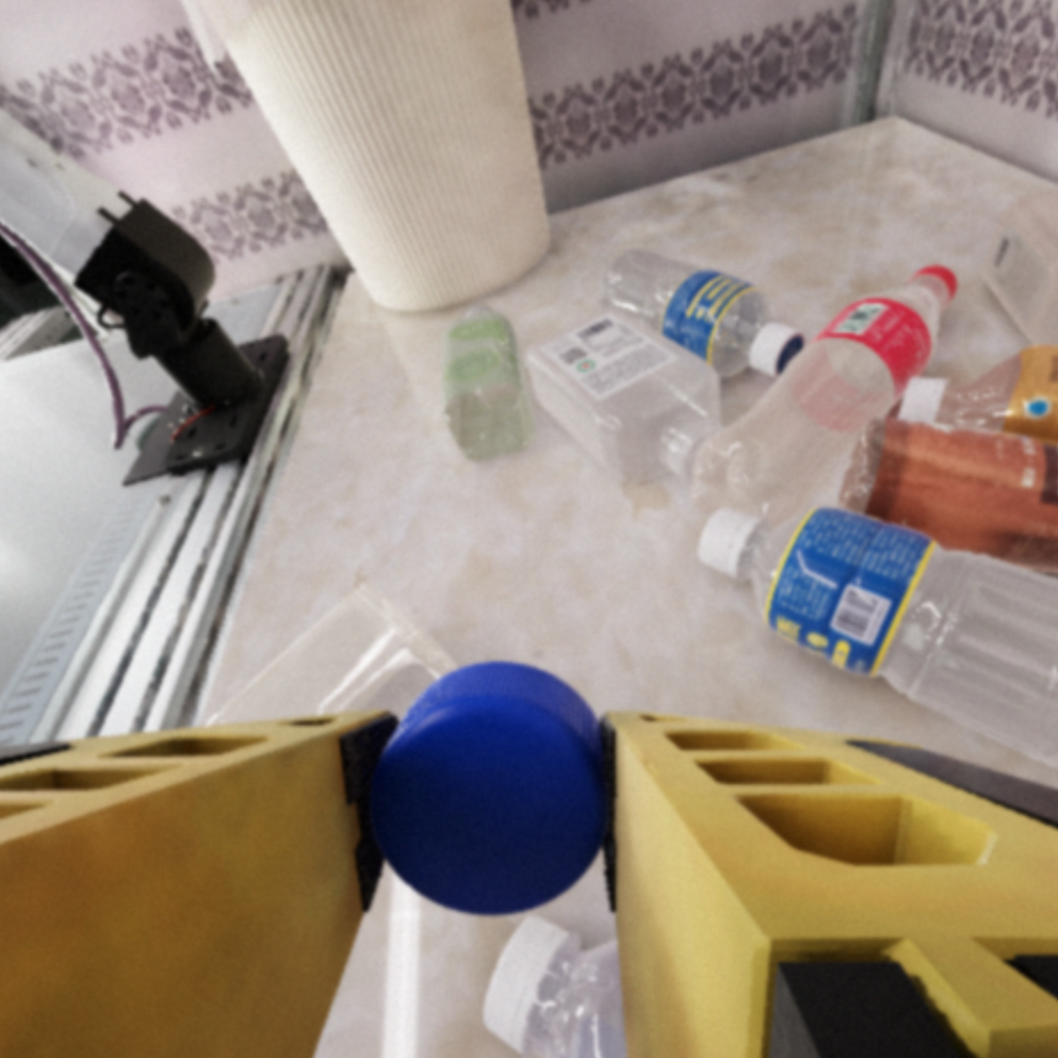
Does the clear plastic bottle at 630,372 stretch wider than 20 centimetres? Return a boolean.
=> False
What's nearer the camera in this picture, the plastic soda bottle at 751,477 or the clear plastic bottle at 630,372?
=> plastic soda bottle
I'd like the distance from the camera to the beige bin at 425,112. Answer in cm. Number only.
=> 42.7
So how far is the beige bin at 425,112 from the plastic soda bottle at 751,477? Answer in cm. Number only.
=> 42.4
